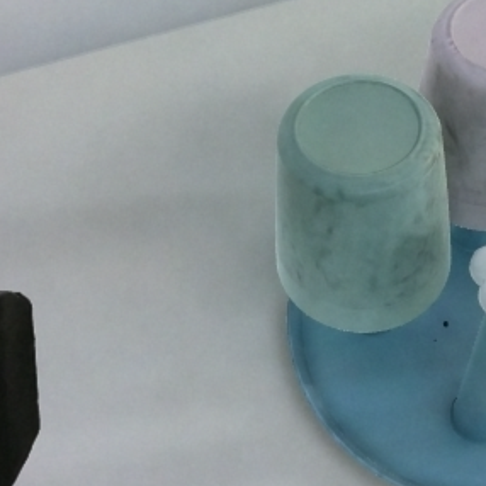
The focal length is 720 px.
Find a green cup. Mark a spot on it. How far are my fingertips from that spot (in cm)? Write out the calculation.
Where the fingertips would meet: at (348, 355), depth ≈ 10.1 cm
Green cup: at (384, 213), depth ≈ 23.9 cm
Forward = object depth - fingertip depth = 23.9 - 10.1 = 13.8 cm
Right of the fingertips ≈ 1.1 cm
Down from the fingertips ≈ -2.3 cm
Total distance = √(forward² + right² + down²) = √(13.8² + 1.1² + (-2.3)²) = 14.0 cm
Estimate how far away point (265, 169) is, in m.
0.410
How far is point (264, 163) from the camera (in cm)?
41.1
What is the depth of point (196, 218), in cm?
39.5
